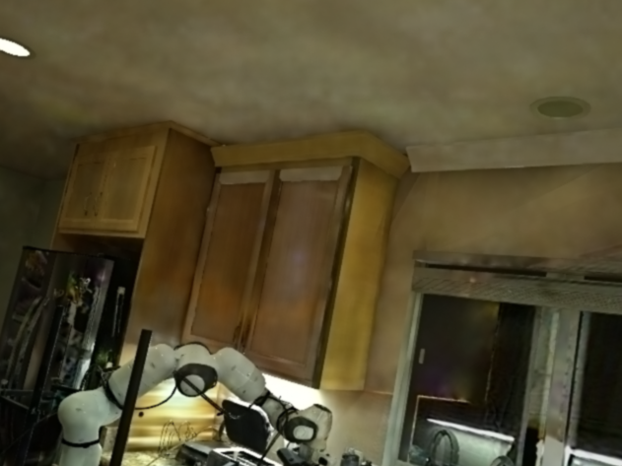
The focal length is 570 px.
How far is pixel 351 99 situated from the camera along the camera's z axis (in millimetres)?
2065

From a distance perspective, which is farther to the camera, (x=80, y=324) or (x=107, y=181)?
(x=107, y=181)

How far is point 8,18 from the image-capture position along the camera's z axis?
193.0cm

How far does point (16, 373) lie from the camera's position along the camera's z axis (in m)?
2.613

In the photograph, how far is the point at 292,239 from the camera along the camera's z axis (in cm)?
241.2

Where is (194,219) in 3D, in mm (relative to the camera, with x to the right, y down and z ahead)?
(-577, -66, 2822)

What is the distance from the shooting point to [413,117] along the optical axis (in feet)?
6.950

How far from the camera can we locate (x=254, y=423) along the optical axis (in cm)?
253.4

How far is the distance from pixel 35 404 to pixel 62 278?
92.1cm

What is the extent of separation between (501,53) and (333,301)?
108.6 cm

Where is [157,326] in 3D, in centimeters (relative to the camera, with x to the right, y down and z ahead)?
(-72.8, 44.4, 267.6)

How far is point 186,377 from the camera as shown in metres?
1.624

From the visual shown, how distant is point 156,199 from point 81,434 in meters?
1.274

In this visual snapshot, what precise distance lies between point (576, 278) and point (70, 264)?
2159 millimetres

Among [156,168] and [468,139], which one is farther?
[156,168]

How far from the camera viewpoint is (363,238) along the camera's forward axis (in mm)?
2347

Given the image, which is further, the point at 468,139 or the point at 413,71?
the point at 468,139
